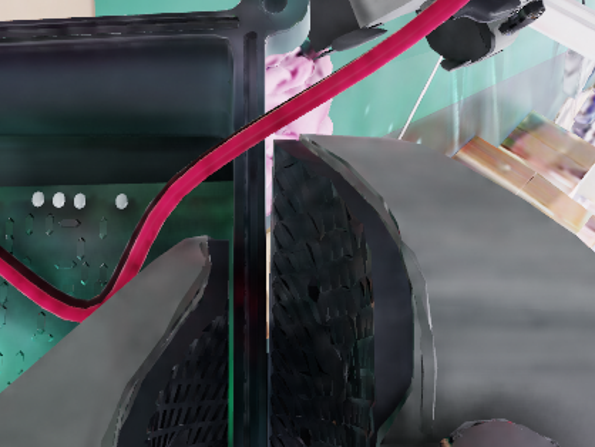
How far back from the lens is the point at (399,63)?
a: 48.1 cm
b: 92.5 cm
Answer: b
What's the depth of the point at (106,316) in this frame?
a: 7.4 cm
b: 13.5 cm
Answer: a
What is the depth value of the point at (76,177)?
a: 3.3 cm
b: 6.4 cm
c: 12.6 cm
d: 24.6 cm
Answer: c
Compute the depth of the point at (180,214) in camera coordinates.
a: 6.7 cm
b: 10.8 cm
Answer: b
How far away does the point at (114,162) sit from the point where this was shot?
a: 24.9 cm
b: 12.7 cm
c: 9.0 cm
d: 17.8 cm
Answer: b
